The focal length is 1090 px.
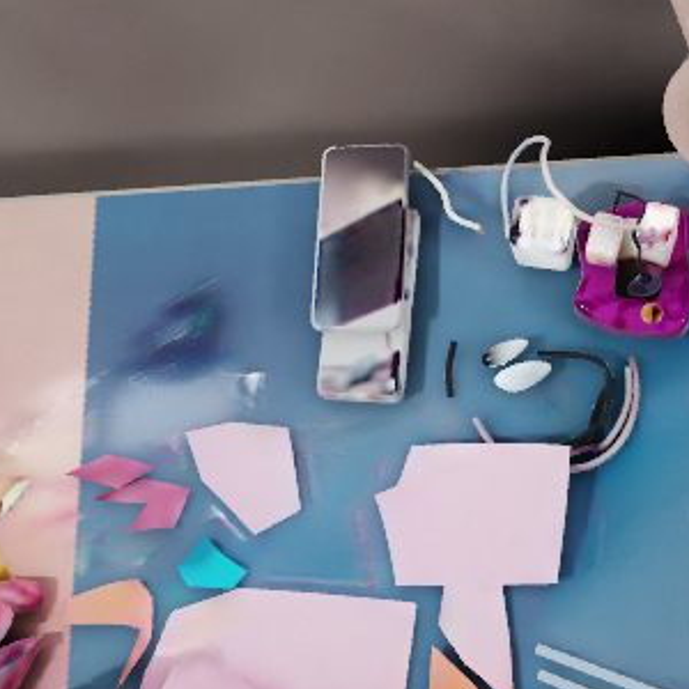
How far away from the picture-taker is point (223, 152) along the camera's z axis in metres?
1.824

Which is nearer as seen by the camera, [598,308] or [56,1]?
[598,308]

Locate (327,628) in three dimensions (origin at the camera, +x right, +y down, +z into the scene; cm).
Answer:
(-1.2, 21.2, 84.2)

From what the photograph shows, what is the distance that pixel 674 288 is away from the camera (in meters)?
0.807

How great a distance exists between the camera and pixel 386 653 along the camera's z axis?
2.711ft

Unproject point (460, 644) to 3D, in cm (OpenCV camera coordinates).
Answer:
(8.6, 21.9, 81.1)

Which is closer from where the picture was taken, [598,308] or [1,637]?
[598,308]

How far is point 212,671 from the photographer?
0.850 metres

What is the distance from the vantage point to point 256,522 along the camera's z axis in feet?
2.875

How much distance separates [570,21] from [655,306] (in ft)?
3.456

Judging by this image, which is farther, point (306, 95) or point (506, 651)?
point (306, 95)

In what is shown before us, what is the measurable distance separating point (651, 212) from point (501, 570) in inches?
11.23

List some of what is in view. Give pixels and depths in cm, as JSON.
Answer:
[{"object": "phone", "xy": [357, 214], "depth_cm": 89.2}]

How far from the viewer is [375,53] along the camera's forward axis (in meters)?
1.800

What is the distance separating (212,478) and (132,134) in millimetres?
1117

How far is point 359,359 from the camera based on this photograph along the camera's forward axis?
872mm

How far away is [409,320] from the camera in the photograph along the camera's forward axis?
88.1cm

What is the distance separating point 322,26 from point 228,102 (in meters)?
0.205
